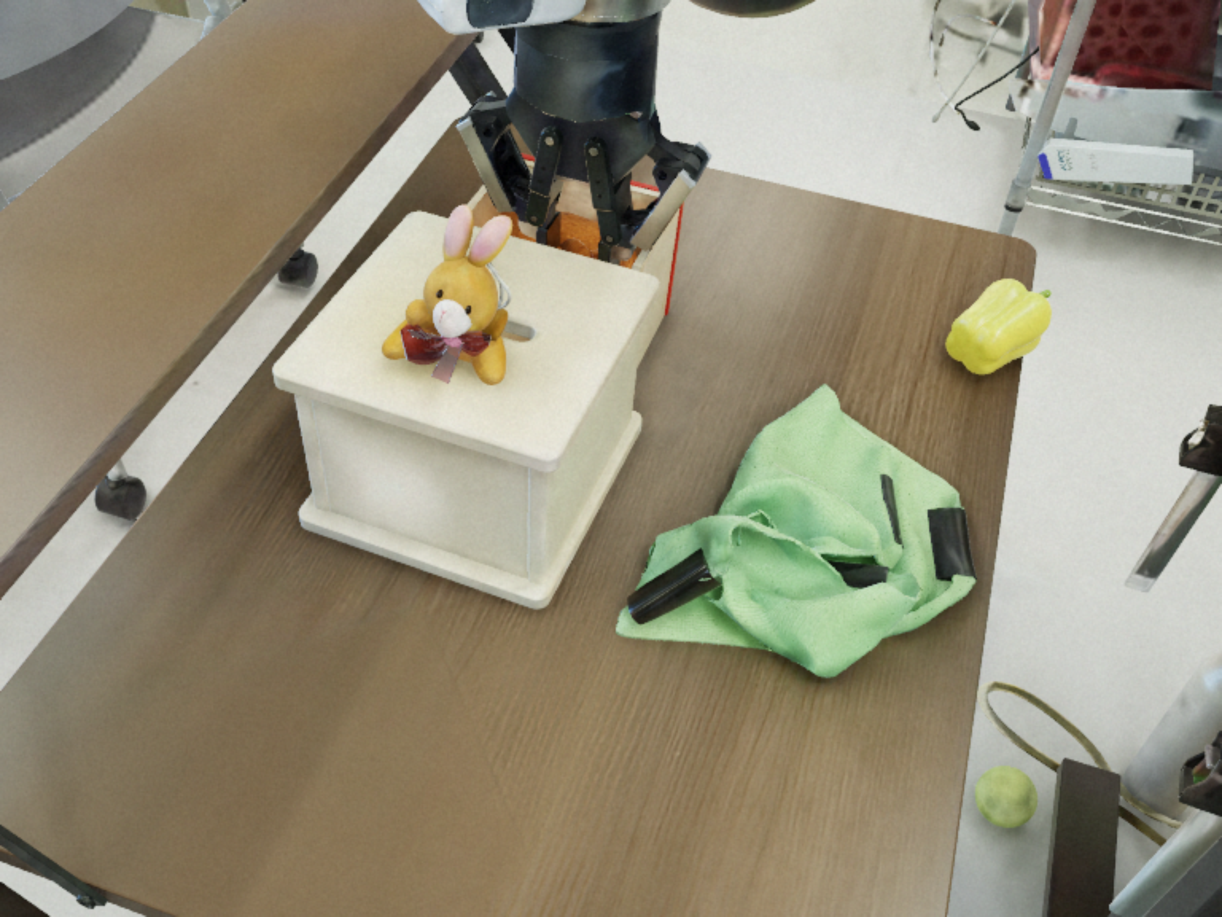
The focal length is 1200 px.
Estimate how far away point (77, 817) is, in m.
0.536
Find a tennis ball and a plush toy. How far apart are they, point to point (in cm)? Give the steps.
Tennis ball: pixel (1009, 787), depth: about 127.5 cm
Plush toy: pixel (455, 301), depth: about 55.0 cm
Difference in the image plane: about 64.9 cm
Depth difference = 127.5 - 55.0 = 72.5 cm
Distance = sqrt(difference in the image plane^2 + depth difference^2) = sqrt(64.9^2 + 72.5^2) = 97.3 cm
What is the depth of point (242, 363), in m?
1.760
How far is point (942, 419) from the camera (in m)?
0.738
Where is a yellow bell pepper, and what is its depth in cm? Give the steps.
Location: (985, 331)
Opposite edges: (964, 365), (1036, 293)
Span in pixels = sqrt((1036 - 964)^2 + (365 - 293)^2) = 102 px
Physical span: about 6.2 cm
Depth = focal length * physical span / span in pixels = 1200 * 6.2 / 102 = 72.9 cm
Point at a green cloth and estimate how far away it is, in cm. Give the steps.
Location: (788, 567)
Opposite edges: (724, 500), (873, 647)
Span in pixels = sqrt((873 - 724)^2 + (647 - 500)^2) = 209 px
Physical span: about 11.2 cm
Depth = focal length * physical span / span in pixels = 1200 * 11.2 / 209 = 64.3 cm
